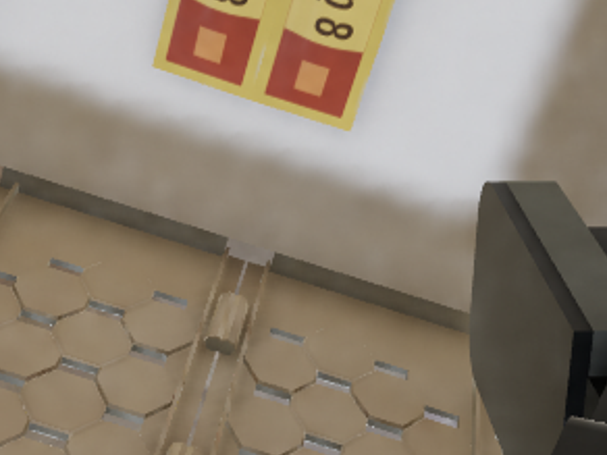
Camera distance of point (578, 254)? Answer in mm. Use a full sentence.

The range from the camera to point (578, 254) is 134 mm.

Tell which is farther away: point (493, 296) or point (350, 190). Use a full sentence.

Of point (493, 296) and point (350, 190), the one with the larger depth is point (350, 190).

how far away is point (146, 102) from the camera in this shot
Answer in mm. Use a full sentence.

The depth of point (146, 102) is 596 mm.

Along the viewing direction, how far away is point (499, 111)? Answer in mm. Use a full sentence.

The camera is separated from point (499, 111) by 582 mm.

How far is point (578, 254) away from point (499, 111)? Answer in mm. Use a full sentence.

Point (578, 254) and point (499, 111) sit about 453 mm from each other.

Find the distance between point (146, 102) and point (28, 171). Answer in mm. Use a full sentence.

The Euclidean distance from point (146, 102) to point (28, 171) measures 60 mm.

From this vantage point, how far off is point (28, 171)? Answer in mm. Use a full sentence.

The distance from the camera to point (28, 171) is 615 mm.

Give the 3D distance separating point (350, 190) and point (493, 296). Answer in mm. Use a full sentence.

The real-world distance between point (350, 190) and point (493, 296) is approximately 454 mm.

